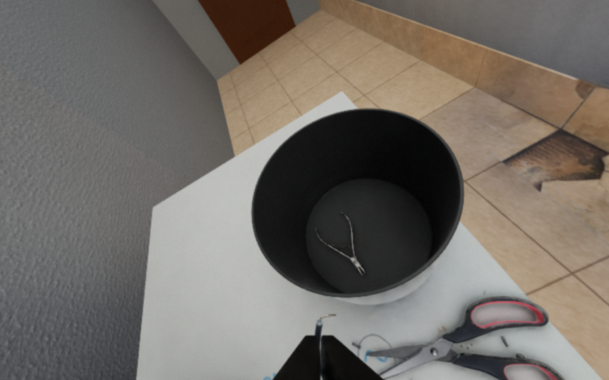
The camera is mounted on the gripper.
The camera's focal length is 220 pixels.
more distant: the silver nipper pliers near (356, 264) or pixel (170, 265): pixel (170, 265)
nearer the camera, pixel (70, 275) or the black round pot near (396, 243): black round pot near (396, 243)
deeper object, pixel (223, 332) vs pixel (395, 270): pixel (223, 332)
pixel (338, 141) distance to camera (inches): 12.0
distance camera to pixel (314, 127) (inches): 11.0
